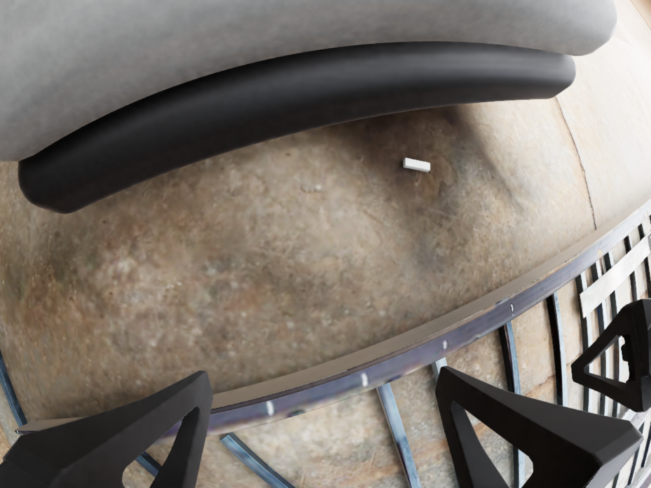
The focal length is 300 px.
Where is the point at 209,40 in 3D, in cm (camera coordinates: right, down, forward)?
(-4.5, -7.8, 9.1)

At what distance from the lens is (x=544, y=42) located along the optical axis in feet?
0.444

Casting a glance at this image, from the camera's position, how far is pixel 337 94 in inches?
6.19

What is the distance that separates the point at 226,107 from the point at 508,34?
0.564ft

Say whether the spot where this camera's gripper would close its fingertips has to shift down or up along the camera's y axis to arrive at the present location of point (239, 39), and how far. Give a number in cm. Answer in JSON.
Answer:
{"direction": "up", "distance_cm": 13.5}

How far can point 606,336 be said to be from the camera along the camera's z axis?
129 millimetres

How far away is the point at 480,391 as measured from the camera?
7.4 cm

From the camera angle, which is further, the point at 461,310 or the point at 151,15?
the point at 461,310

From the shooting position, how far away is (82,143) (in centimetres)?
12.3

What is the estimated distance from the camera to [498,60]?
165 mm

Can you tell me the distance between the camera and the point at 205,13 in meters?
0.078

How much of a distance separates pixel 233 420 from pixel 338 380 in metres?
0.088

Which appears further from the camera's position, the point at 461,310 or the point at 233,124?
the point at 461,310

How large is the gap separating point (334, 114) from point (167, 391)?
0.561 feet

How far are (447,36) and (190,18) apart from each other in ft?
0.424

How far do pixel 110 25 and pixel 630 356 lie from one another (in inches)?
11.79

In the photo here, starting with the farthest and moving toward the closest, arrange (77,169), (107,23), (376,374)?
1. (376,374)
2. (77,169)
3. (107,23)

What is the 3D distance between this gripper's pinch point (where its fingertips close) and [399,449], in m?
0.195

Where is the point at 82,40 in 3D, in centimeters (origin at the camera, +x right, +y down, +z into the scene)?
(-8.6, -7.2, 6.4)

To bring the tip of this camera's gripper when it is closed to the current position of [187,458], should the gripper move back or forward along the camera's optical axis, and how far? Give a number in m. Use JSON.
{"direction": "back", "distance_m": 0.030}

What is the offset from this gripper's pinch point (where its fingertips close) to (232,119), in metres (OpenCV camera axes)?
(-0.050, -0.121, 0.043)

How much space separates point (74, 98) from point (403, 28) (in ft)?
0.495

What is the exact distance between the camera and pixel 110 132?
126mm

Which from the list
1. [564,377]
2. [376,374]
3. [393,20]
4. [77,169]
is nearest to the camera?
[393,20]

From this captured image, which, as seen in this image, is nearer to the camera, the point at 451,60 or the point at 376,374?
the point at 451,60

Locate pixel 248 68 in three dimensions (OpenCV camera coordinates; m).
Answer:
(-0.040, -0.092, 0.137)

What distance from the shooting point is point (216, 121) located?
0.476 ft
